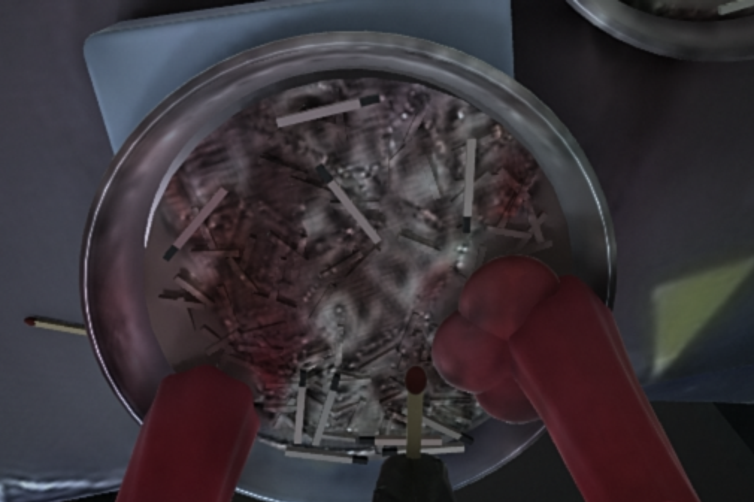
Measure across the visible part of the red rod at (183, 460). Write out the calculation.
Real size ≈ 2.9 cm
Endpoints: (136, 443), (238, 480)
Size in pixels = √((238 − 136)² + (480 − 443)²) = 109 px
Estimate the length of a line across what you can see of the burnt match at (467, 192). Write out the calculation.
Real size ≈ 2.6 cm
Endpoints: (465, 232), (471, 137)
Size in pixels = √((471 − 465)² + (232 − 137)²) = 95 px
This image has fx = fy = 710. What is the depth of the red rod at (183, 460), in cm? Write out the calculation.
Depth = focal length × real size ÷ size in pixels = 710 × 2.9 ÷ 109 = 18.9 cm
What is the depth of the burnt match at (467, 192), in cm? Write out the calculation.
Depth = focal length × real size ÷ size in pixels = 710 × 2.6 ÷ 95 = 19.4 cm
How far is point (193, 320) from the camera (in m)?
0.205
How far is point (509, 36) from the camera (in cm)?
18.7
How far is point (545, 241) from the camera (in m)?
0.198
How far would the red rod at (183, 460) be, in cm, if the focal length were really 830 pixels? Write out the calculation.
Depth = focal length × real size ÷ size in pixels = 830 × 2.9 ÷ 109 = 22.1 cm
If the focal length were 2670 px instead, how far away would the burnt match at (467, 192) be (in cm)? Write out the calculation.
Depth = focal length × real size ÷ size in pixels = 2670 × 2.6 ÷ 95 = 73.1 cm
